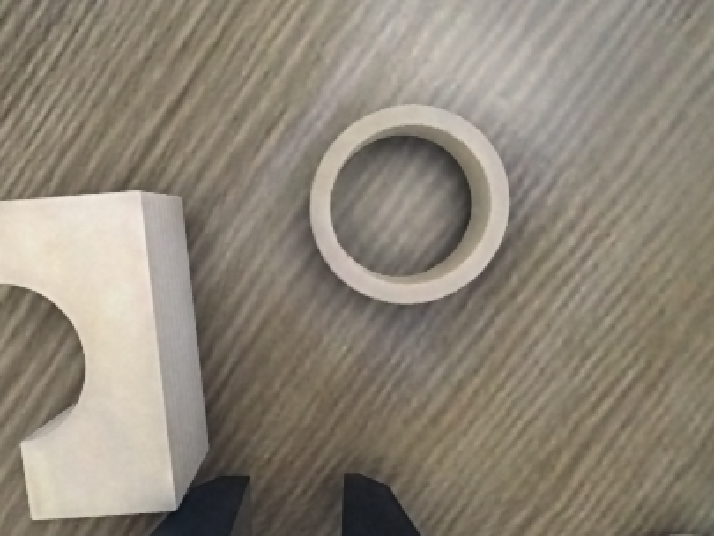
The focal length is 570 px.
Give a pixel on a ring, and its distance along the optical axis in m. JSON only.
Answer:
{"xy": [478, 253], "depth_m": 0.121}

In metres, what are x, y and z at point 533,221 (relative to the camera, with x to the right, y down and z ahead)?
(0.041, -0.011, 0.137)

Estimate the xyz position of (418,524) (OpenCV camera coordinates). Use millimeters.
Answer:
(15, 63, 143)

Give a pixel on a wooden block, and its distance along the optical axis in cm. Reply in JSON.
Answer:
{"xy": [147, 328], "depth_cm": 10.5}

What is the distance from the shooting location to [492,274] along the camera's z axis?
13.8 centimetres

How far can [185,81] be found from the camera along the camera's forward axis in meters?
0.130

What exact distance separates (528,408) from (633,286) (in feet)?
0.125

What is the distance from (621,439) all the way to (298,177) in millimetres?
101

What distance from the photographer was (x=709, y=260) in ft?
0.459

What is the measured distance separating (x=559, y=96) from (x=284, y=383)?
93mm

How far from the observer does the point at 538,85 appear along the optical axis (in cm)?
13.4

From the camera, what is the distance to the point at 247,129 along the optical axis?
0.431 ft

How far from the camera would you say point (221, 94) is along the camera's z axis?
0.130m

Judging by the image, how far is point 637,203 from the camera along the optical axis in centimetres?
13.8

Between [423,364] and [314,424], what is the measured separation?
3.0 cm

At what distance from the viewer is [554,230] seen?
0.137 m
